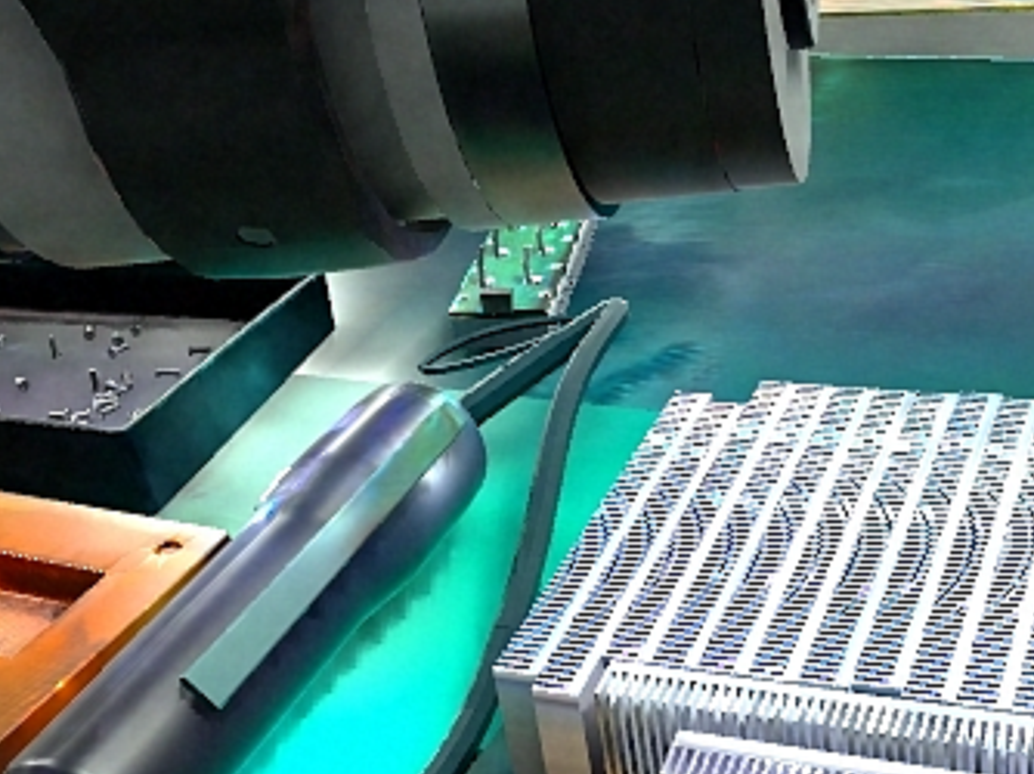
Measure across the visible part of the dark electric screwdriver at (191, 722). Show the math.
True span ≈ 4.9 cm
Edge pixels: (117, 654), (241, 768)
Apparent span = √((241 - 117)² + (768 - 654)²) = 168 px
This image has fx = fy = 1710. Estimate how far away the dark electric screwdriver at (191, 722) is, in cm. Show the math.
Distance = focal length · true span / apparent span = 1710 · 4.9 / 168 = 49.9 cm
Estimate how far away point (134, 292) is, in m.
0.824
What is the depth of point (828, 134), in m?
0.960
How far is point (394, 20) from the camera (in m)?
0.214
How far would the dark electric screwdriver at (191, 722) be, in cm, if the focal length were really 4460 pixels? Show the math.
Distance = focal length · true span / apparent span = 4460 · 4.9 / 168 = 130.1 cm
